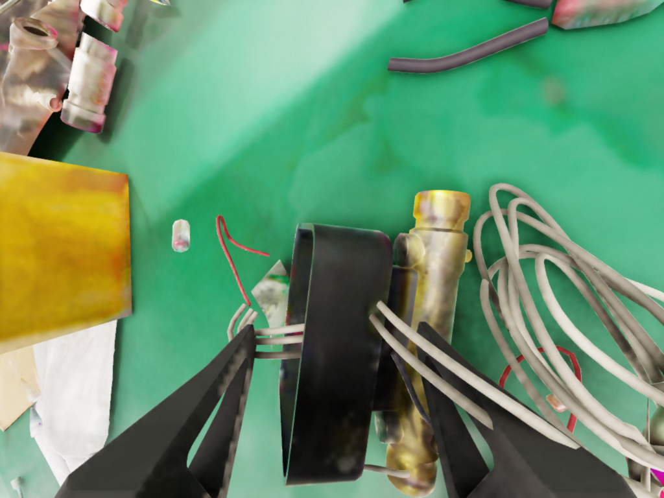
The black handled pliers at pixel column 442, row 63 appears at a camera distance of 167 mm.
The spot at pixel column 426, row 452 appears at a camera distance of 147 mm.
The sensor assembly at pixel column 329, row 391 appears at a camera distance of 118 mm.
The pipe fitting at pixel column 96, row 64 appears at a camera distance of 262 mm.
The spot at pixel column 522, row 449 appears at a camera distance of 64 mm.
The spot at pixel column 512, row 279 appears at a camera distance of 112 mm.
